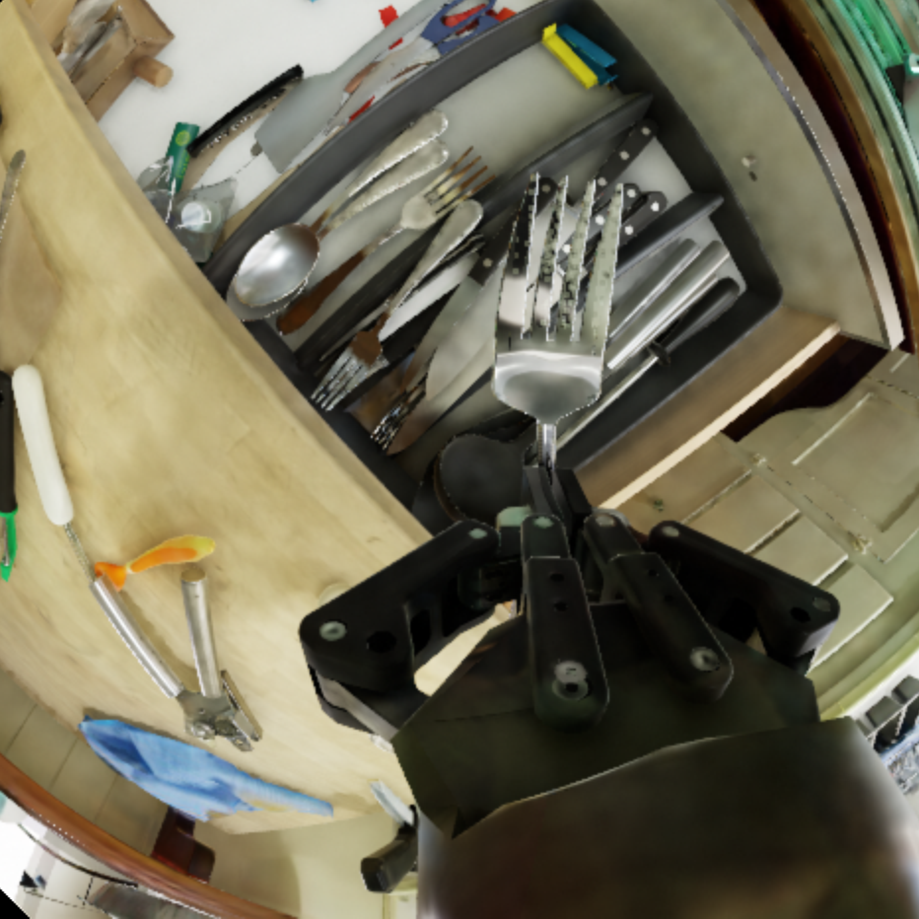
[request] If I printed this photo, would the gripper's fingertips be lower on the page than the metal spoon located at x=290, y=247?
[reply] Yes
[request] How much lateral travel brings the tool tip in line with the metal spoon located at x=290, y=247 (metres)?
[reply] 0.175 m to the left
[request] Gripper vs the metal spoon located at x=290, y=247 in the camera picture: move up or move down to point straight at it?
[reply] Up
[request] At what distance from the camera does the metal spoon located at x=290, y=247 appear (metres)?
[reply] 0.330 m
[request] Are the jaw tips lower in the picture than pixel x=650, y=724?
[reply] No
